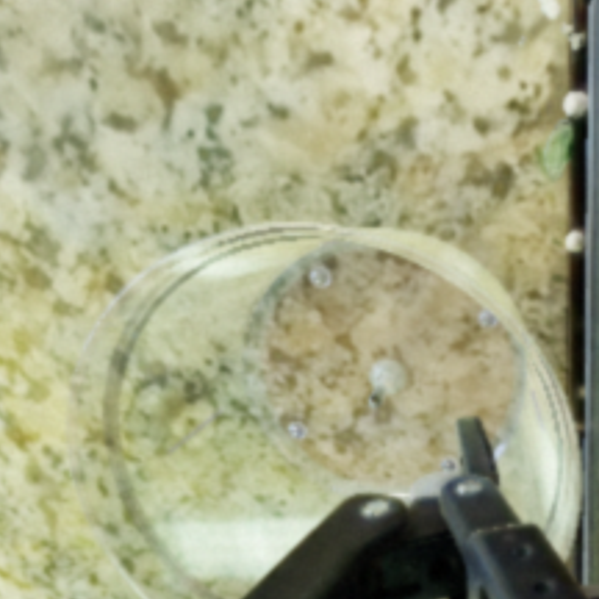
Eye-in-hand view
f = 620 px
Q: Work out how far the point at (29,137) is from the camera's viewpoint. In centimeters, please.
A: ~28.4 centimeters
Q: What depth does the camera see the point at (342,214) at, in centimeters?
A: ~25.2 centimeters
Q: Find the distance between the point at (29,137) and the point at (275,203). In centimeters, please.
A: ~9.5 centimeters
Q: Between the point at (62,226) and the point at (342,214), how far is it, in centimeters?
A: ~11.3 centimeters
